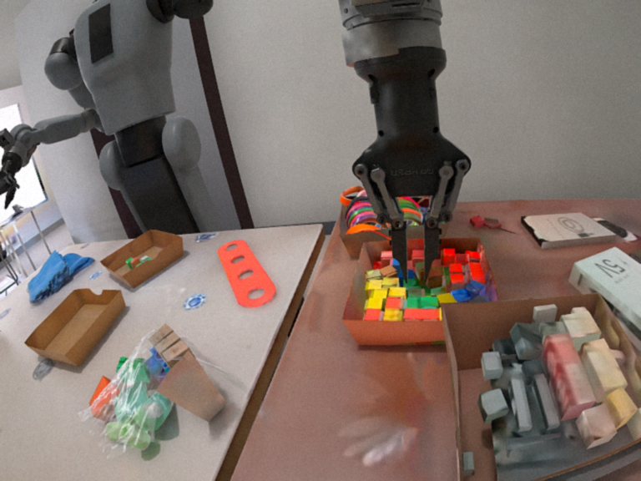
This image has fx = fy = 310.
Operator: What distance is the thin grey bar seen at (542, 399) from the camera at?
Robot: About 12.7 cm
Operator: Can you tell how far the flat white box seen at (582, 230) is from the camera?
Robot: About 32.5 cm
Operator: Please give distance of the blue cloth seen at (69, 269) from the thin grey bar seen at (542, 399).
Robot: About 78.3 cm
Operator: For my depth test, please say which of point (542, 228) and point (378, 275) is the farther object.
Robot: Point (542, 228)
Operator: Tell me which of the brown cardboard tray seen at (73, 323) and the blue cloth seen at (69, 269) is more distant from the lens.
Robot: The blue cloth
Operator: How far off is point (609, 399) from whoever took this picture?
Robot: About 9.9 cm
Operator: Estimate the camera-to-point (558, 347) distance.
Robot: About 14.2 cm
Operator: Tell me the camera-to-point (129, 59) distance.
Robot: About 53.1 cm
